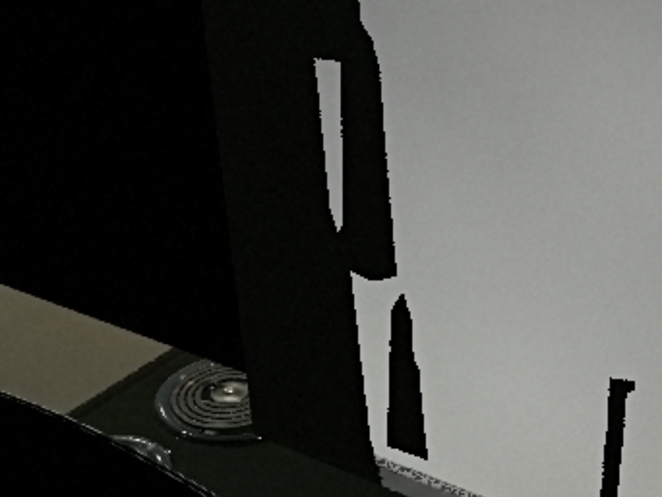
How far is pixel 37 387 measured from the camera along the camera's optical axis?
1594 mm

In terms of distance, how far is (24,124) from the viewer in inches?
27.94

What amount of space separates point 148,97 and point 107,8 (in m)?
0.058

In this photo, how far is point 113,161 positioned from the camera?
0.665 m

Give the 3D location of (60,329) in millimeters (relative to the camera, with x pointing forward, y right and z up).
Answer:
(1763, -478, -145)

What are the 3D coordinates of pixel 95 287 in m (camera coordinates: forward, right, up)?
(0.734, -0.173, -0.029)

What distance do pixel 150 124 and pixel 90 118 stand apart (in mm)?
57

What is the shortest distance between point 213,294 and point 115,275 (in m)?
0.098

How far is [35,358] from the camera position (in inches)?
66.04

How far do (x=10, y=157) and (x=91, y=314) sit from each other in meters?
0.129

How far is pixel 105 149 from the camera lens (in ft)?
2.182

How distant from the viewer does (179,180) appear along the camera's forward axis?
632 millimetres

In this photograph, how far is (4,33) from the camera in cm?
68.3

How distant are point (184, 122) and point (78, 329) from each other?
1.225 meters

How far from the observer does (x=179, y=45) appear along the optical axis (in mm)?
586

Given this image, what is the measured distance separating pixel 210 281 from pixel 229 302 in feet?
0.064

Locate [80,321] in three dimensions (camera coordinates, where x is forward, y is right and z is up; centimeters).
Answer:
(178.5, -45.0, -13.3)

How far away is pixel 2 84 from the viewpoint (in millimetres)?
706
